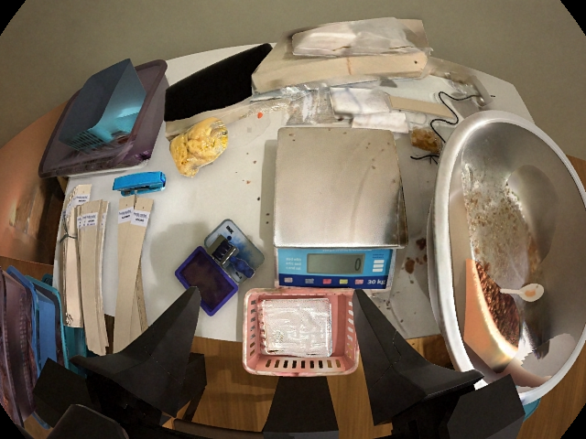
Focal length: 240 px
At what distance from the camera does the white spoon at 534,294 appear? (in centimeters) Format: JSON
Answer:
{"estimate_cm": 32.2}
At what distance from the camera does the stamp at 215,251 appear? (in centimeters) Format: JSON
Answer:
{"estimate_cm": 38.2}
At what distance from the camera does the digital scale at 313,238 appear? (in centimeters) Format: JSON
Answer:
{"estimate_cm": 32.1}
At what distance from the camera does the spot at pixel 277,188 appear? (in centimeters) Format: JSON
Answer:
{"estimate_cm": 34.2}
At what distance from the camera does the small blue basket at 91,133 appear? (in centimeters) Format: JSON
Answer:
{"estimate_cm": 29.4}
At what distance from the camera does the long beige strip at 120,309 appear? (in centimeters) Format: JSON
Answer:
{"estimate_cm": 35.7}
